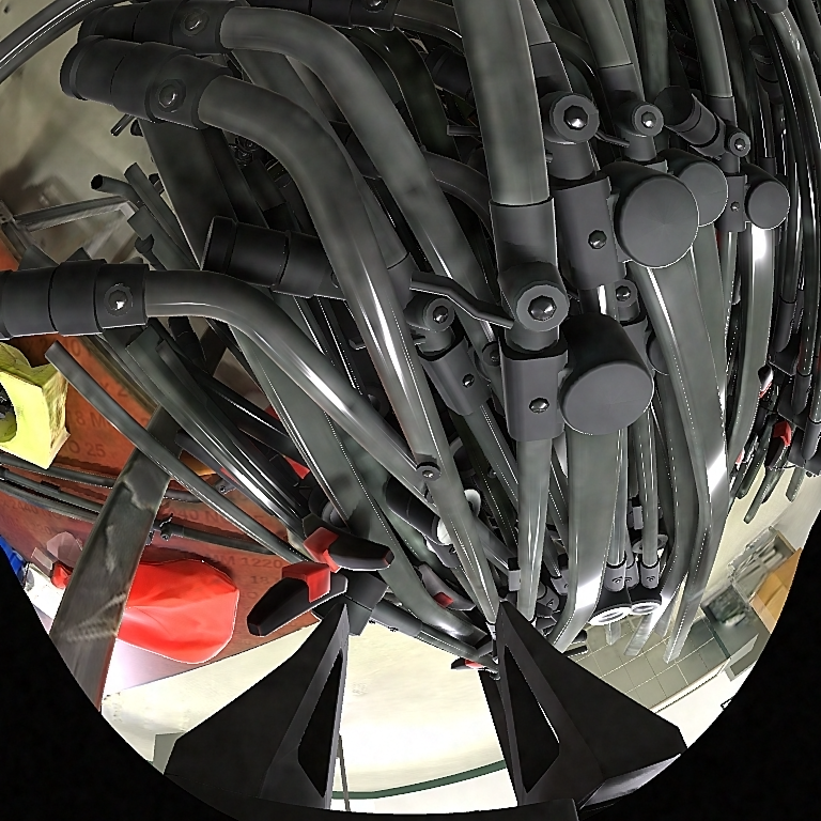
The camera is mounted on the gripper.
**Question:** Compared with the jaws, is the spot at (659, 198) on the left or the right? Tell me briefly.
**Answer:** Right, I think.

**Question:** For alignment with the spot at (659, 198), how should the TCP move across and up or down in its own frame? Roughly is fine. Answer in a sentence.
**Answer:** The gripper should go 3 inches to the right and 5 inches up.

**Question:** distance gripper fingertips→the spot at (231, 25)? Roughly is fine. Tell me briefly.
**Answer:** Around 9 inches to the spot at (231, 25).

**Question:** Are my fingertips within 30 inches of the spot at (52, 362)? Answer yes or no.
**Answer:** Yes

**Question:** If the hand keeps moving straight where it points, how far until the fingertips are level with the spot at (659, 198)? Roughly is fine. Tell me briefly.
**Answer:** 2 inches more.

